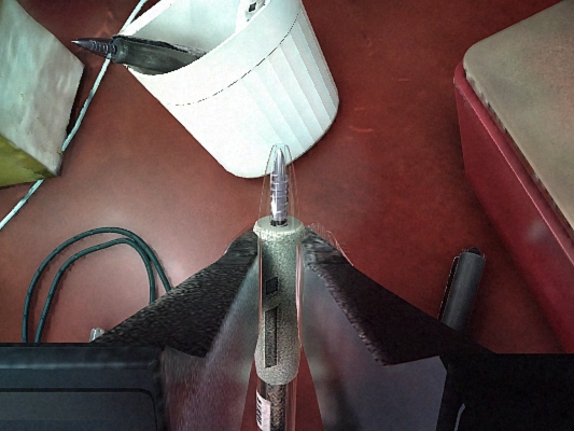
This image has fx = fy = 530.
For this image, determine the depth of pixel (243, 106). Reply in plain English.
Somewhere near 247mm.
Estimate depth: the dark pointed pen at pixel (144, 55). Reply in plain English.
The depth is 227mm.
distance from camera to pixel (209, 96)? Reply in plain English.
Roughly 234mm.
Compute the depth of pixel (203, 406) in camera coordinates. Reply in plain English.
It's roughly 62mm from the lens.
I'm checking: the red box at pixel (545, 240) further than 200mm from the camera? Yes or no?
No.
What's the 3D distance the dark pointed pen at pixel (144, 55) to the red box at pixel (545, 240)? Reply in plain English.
About 173mm.
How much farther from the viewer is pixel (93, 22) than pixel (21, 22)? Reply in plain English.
Just about 80mm.
